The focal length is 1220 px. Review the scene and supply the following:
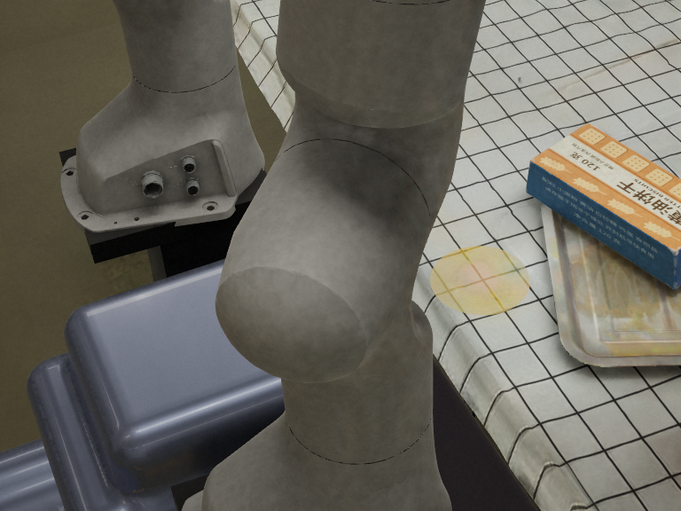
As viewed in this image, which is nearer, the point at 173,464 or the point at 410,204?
the point at 410,204

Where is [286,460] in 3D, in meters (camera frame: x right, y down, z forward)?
(-0.040, 0.153, 0.907)

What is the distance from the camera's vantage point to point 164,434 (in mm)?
1072

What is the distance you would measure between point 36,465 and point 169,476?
473 millimetres

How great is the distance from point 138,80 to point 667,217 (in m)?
0.543

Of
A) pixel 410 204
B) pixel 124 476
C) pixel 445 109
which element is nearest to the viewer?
pixel 445 109

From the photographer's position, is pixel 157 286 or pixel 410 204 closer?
pixel 410 204

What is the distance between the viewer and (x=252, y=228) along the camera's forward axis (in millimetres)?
702

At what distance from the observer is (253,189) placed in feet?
4.298

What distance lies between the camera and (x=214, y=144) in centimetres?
124.6

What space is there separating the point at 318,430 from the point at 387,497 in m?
0.085

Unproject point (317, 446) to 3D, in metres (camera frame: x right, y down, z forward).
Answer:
(-0.017, 0.136, 0.867)

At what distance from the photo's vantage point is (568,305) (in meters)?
1.174

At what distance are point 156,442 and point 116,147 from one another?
0.337 m

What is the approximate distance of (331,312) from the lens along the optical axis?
2.205 feet

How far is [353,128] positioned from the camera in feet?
2.431

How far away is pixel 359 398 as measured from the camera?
2.664 ft

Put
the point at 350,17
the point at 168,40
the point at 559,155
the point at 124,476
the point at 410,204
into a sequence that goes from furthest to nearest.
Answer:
the point at 559,155 → the point at 168,40 → the point at 124,476 → the point at 410,204 → the point at 350,17

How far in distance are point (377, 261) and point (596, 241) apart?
0.611 meters

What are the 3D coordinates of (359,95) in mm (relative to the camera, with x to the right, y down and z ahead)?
(10, -84, 641)

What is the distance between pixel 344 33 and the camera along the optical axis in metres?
0.617

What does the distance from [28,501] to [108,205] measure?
1.426ft

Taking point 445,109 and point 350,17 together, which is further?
point 445,109
